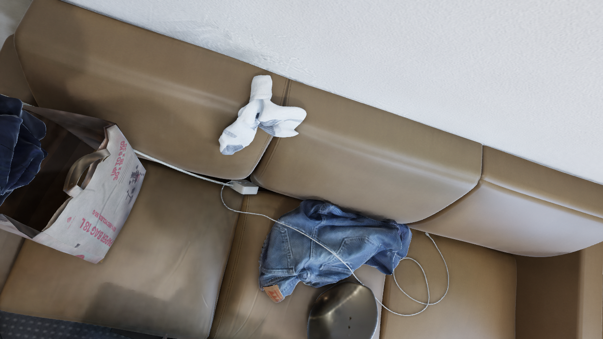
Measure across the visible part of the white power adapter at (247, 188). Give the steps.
Physical size: about 9.3 cm
Endpoints: (230, 187), (258, 189)
Size in the image = sqrt((258 - 230)^2 + (189 - 187)^2) = 28 px
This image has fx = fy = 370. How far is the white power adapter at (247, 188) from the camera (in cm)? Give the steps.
Distance from the camera = focal length * physical size / size in the image = 370 * 9.3 / 28 = 122.9 cm
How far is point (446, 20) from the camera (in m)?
0.600
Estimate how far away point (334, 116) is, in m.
0.939
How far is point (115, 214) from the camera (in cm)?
101.4
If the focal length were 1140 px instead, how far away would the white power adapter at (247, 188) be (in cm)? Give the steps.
Distance from the camera = focal length * physical size / size in the image = 1140 * 9.3 / 28 = 378.6 cm
